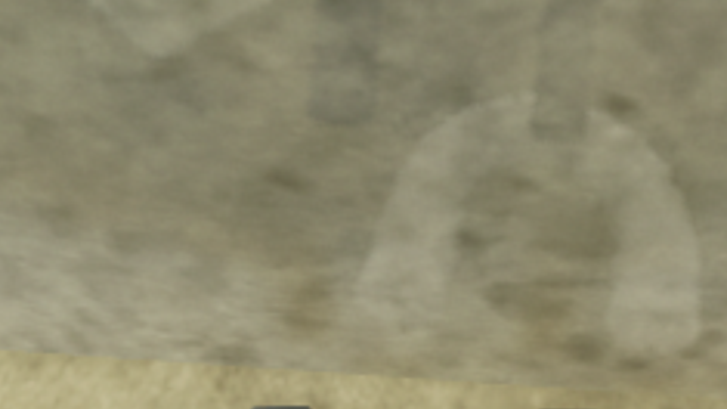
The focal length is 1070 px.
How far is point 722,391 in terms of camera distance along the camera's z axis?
6.16 inches

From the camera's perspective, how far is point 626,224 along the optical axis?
0.424 ft

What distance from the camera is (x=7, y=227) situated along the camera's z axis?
0.467ft

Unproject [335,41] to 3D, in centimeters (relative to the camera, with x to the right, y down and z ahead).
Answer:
(-0.3, -1.7, 11.1)

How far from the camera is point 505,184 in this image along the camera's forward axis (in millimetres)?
126

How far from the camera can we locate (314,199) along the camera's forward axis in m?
0.132

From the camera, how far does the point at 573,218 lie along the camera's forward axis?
0.129 metres

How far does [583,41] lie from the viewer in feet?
0.354

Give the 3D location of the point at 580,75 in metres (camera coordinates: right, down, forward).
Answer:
(0.023, -0.014, 0.112)

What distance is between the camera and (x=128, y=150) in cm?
12.8

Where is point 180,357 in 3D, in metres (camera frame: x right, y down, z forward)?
(-0.027, 0.023, 0.163)

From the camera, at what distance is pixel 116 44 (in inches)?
4.53
